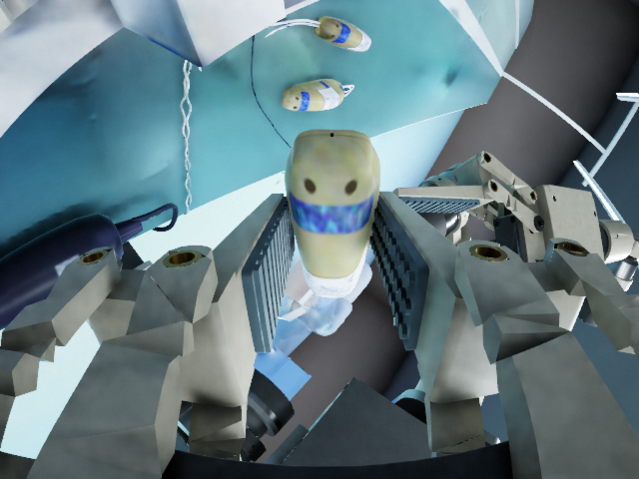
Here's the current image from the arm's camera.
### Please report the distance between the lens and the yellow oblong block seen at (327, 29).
Somewhere near 24.3 cm.

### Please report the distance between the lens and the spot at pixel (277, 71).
Somewhere near 25.6 cm.

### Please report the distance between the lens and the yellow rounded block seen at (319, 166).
Somewhere near 7.6 cm.

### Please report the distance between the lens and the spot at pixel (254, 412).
Somewhere near 33.3 cm.

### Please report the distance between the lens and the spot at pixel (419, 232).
Somewhere near 6.2 cm.

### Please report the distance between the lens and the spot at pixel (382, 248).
Somewhere near 7.8 cm.

